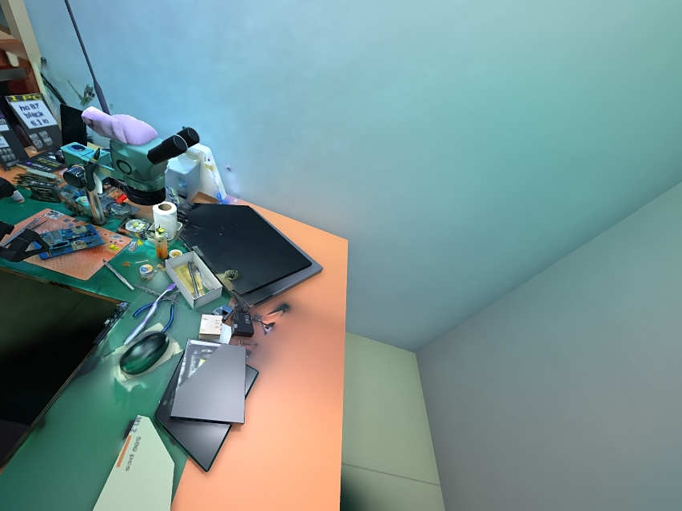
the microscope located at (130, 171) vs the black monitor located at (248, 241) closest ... the microscope
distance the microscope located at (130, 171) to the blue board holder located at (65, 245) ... 30.1 cm
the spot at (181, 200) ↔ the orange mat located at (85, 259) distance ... 32.3 cm
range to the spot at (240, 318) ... 64.7 cm
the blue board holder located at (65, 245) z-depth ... 55.8 cm
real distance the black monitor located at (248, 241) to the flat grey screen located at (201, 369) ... 44.1 cm
